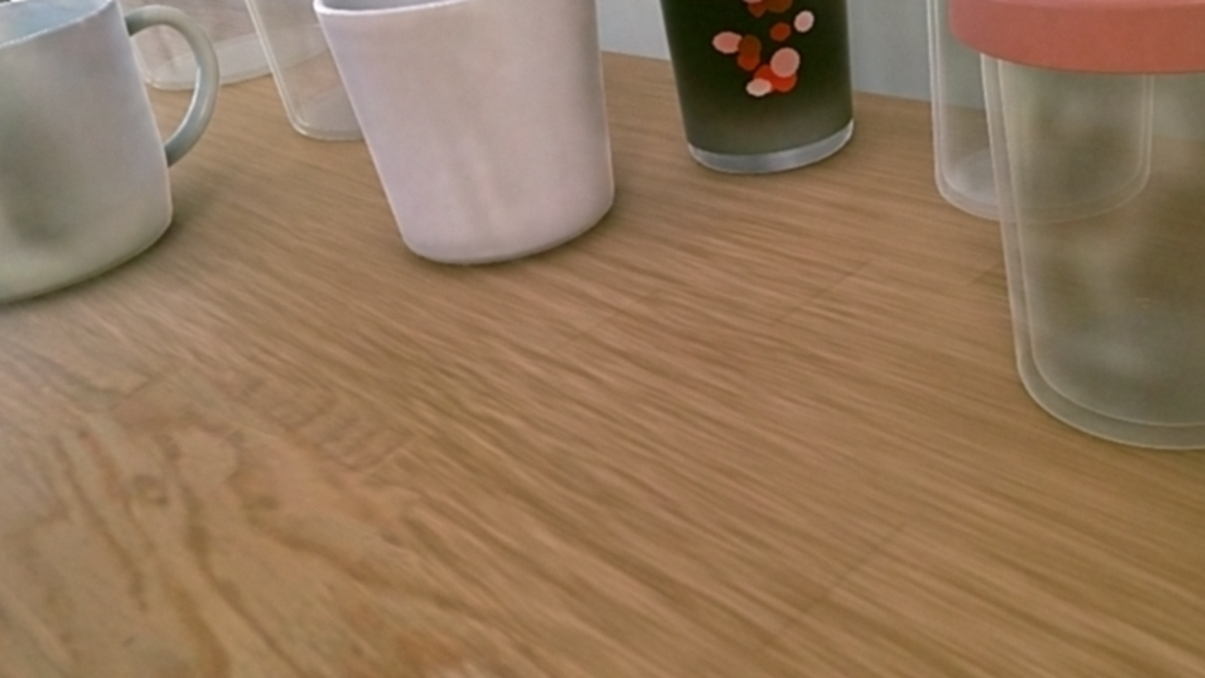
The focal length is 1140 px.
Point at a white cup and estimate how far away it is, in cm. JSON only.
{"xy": [515, 142], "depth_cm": 32.9}
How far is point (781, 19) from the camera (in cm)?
35.0
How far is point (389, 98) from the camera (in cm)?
32.3
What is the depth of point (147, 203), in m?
0.400
